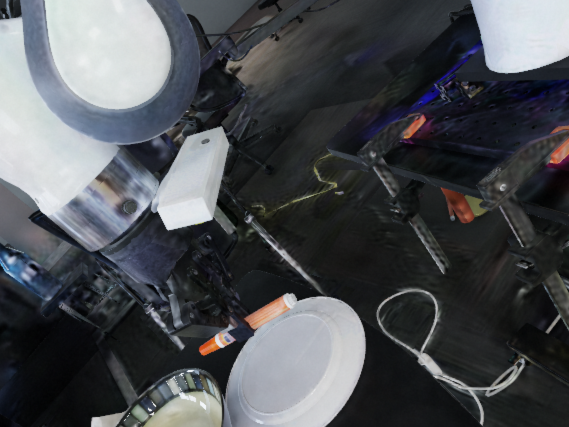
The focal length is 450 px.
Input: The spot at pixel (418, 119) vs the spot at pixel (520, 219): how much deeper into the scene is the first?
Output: 17.2 centimetres
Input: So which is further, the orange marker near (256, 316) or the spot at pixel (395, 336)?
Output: the spot at pixel (395, 336)
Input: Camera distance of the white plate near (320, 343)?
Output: 49.5 centimetres
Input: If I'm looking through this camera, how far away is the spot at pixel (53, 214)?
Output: 35.1 centimetres
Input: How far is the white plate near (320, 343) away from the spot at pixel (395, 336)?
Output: 96.9 centimetres
